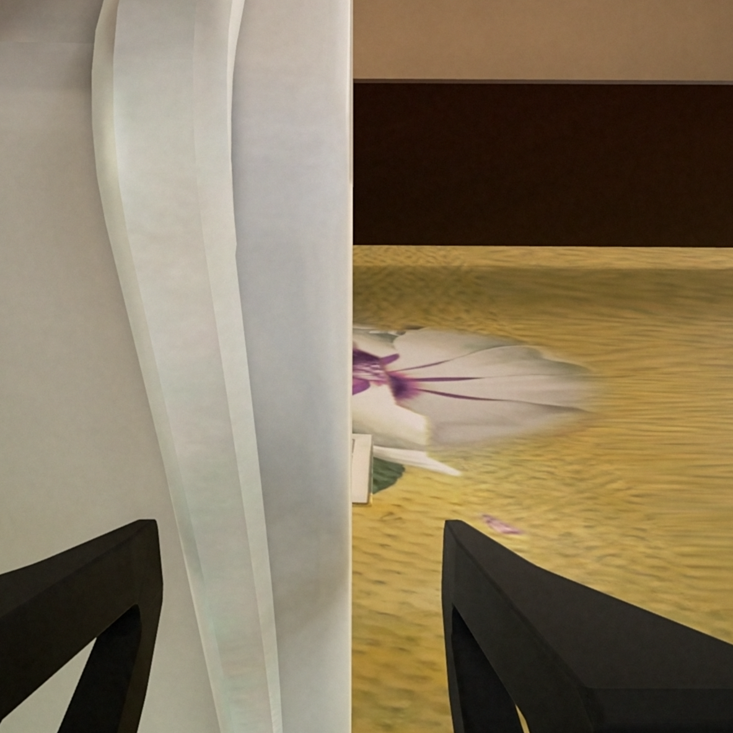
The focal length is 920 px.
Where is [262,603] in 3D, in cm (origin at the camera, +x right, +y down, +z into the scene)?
(-1.7, 4.0, 15.4)

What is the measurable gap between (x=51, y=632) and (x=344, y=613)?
0.078 metres

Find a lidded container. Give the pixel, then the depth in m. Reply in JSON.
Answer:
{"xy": [303, 51], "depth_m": 0.106}

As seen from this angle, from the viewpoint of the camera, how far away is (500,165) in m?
1.967

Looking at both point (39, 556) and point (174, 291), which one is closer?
point (174, 291)

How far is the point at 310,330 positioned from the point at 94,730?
59 mm

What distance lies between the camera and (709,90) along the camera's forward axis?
1.686m

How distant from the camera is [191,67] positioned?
9.3cm

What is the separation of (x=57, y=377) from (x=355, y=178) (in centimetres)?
193.9

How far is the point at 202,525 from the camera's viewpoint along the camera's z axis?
13.7cm

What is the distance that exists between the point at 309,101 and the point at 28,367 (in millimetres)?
60

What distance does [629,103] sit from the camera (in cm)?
172.8

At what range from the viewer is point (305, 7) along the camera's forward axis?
0.115m

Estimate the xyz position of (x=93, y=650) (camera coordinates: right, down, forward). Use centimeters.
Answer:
(-3.8, 4.0, 12.8)

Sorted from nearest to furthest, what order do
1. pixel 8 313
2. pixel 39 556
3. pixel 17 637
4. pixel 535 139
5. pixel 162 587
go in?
pixel 17 637
pixel 8 313
pixel 162 587
pixel 39 556
pixel 535 139

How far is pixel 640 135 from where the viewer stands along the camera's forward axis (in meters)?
1.845

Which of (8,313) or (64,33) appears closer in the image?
(64,33)

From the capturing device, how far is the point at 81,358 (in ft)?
0.428
